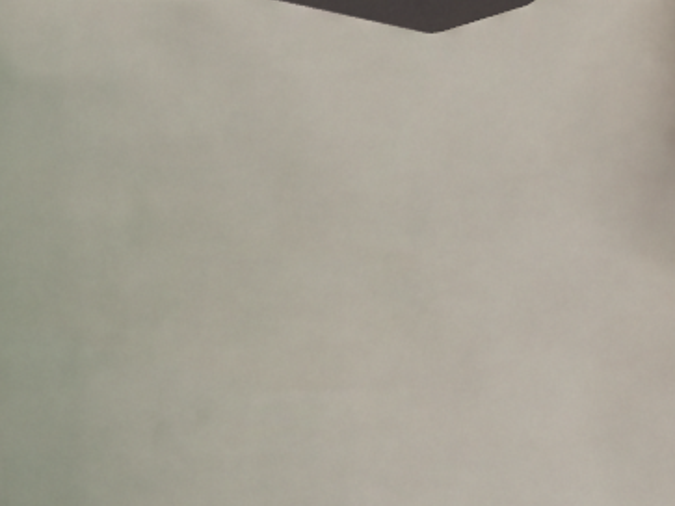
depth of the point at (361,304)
66.2 cm
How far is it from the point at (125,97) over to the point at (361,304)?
4.7 cm
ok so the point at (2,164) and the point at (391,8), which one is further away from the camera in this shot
the point at (2,164)
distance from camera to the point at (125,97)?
68.5 cm
